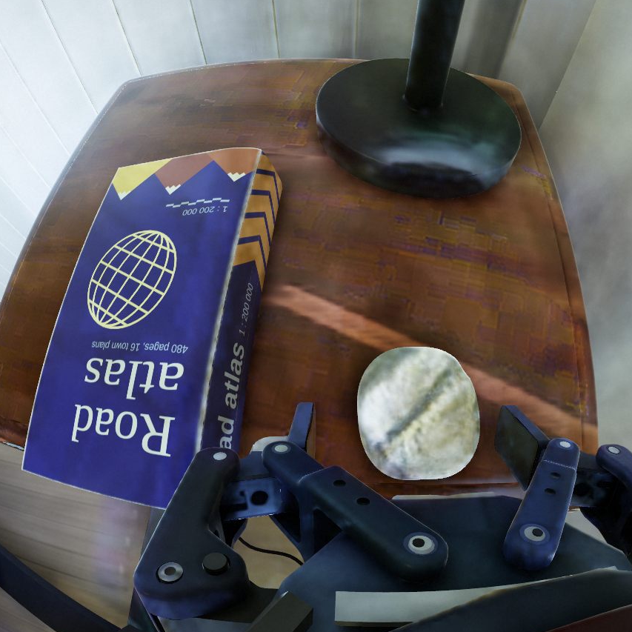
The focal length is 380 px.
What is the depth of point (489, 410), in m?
0.18
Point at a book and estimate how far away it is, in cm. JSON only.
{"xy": [172, 239], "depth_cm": 17.2}
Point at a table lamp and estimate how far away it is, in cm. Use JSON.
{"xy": [361, 114], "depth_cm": 21.2}
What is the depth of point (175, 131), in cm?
24.1
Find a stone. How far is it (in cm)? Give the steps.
Position in the image: (427, 422)
Endpoints: (415, 346), (421, 479)
Span in pixels = sqrt((421 - 415)^2 + (479 - 346)^2) = 133 px
Actual span ≈ 5.7 cm
Distance from the camera = focal length * actual span / span in pixels = 380 * 5.7 / 133 = 16.3 cm
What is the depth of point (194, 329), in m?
0.16
